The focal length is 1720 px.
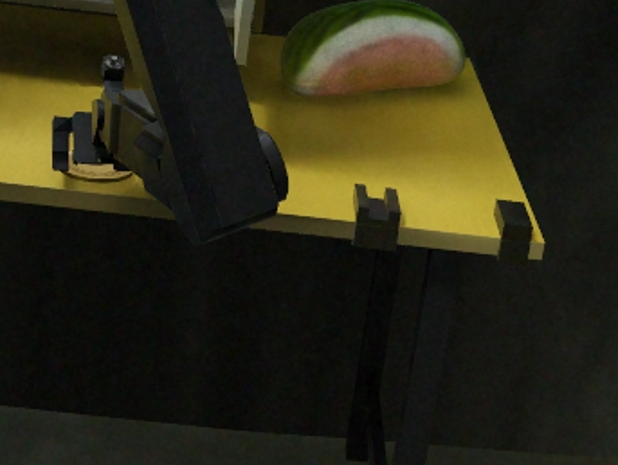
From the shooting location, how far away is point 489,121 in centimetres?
261.2

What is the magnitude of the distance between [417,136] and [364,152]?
0.126 meters

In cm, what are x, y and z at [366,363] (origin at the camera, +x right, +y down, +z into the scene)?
(10.1, 22.9, 302.3)

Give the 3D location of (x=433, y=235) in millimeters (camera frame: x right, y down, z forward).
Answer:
(157, 3, 2178)

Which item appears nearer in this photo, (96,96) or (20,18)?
(96,96)

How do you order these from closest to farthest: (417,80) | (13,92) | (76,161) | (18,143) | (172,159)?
(172,159) → (76,161) → (18,143) → (13,92) → (417,80)

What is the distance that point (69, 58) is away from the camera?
8.636 ft

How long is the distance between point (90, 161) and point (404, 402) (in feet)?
1.950

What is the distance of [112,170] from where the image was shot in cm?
220.4

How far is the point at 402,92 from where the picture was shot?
269.0 centimetres

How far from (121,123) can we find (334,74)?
70.0 centimetres

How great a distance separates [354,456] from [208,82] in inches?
60.11

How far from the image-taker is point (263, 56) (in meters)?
2.773

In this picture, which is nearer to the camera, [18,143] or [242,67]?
[18,143]

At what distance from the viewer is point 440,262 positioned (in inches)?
89.89

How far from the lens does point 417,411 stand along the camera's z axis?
236.9cm

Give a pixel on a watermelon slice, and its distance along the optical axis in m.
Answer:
[318, 56], 2.560 m

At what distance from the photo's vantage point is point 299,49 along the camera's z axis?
2.568m
